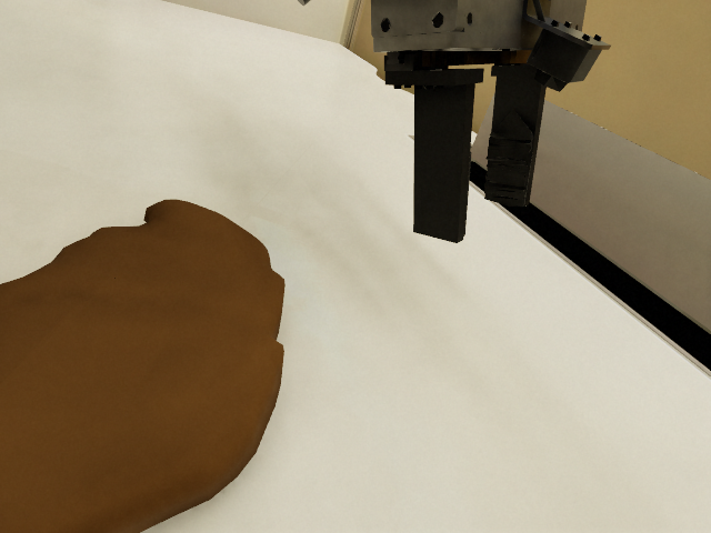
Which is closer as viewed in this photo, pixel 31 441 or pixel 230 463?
pixel 31 441

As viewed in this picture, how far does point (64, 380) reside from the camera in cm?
14.1

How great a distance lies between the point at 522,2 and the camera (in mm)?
206

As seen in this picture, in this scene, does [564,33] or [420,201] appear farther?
[420,201]

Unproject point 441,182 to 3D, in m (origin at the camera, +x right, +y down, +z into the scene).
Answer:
(0.044, -0.043, 0.230)

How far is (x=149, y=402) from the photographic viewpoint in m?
0.142

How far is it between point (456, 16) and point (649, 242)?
417 mm

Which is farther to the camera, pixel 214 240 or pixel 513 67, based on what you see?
pixel 513 67

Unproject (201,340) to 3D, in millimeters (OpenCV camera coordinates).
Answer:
(-60, 29, 174)

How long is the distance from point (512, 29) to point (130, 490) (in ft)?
0.772

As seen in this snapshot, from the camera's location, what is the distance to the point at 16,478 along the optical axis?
0.399 ft

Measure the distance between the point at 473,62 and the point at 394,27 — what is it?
0.052 metres

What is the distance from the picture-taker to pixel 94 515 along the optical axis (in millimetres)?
128

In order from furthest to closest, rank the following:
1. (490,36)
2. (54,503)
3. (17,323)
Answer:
(490,36) > (17,323) > (54,503)

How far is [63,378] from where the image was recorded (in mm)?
142

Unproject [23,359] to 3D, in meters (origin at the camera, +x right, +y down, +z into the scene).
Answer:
(-0.107, 0.030, 0.144)

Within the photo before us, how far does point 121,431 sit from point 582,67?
237mm

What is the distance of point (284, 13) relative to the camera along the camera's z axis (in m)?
1.136

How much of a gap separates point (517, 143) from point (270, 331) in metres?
0.190

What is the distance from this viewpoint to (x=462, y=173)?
221 mm

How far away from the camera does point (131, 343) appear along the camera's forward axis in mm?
160

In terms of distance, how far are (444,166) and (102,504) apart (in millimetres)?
193

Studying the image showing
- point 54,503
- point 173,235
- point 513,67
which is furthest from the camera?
point 513,67
